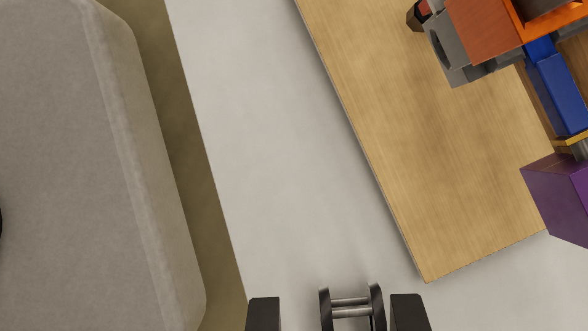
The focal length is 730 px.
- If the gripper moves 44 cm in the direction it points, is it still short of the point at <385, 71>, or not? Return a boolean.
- False
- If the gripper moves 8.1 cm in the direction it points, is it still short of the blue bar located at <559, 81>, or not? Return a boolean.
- False
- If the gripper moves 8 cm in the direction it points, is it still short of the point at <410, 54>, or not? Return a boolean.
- True
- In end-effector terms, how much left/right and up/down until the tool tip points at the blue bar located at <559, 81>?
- Right: 6.4 cm, up: 4.6 cm
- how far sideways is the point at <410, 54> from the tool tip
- Right: 4.5 cm
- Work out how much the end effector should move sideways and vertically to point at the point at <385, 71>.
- Right: 3.3 cm, up: 0.1 cm
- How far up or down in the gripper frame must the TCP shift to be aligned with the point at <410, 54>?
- Up: 0.8 cm
